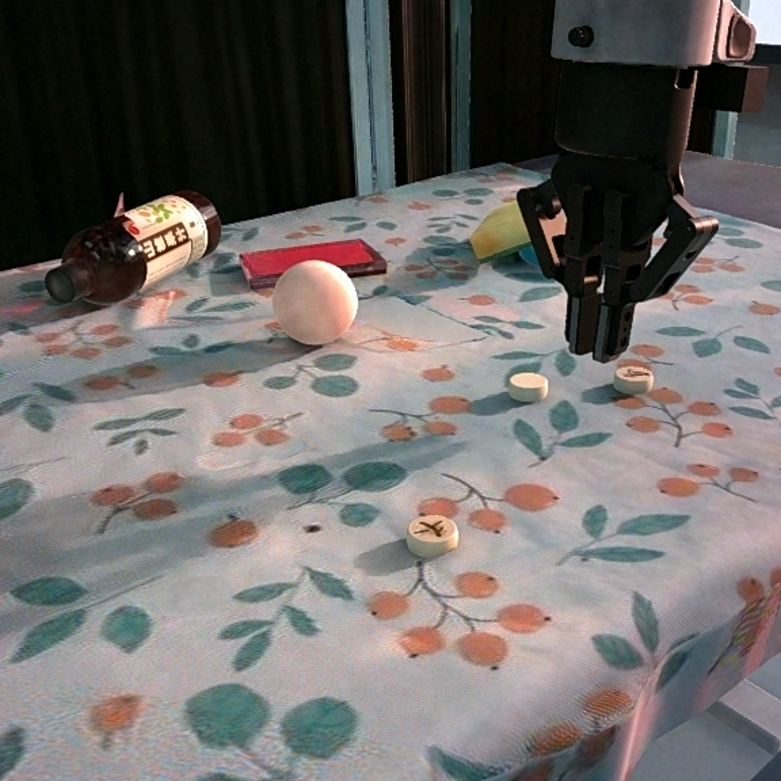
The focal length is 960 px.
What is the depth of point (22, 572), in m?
0.466
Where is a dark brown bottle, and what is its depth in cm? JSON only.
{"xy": [168, 235], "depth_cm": 83.3}
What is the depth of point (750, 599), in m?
0.455
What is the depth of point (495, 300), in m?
0.796
